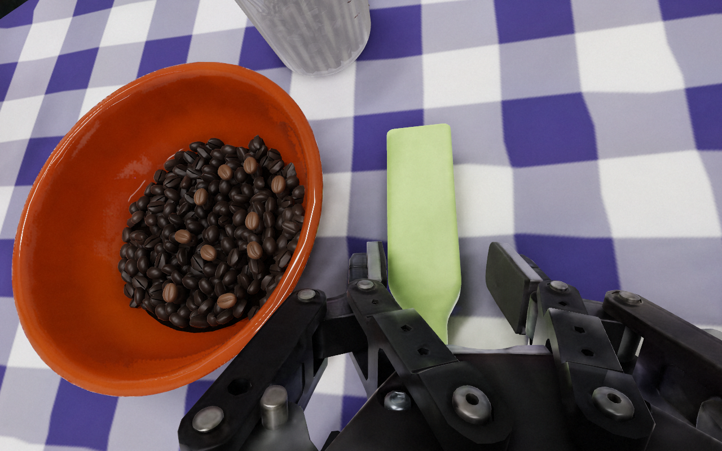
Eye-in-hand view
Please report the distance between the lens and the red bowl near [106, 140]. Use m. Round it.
Somewhere near 0.22 m.
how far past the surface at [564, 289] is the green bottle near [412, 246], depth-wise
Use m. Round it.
Roughly 0.05 m farther from the camera.
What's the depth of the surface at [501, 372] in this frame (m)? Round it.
Looks like 0.09 m.
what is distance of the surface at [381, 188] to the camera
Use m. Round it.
I'd estimate 0.22 m.
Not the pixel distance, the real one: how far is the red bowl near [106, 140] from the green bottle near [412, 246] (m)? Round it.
Just about 0.18 m.
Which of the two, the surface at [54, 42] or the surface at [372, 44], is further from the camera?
The surface at [54, 42] is deeper.
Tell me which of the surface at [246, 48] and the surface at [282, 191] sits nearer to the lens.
The surface at [282, 191], I think.
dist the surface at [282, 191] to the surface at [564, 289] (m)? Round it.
Somewhere around 0.14 m.
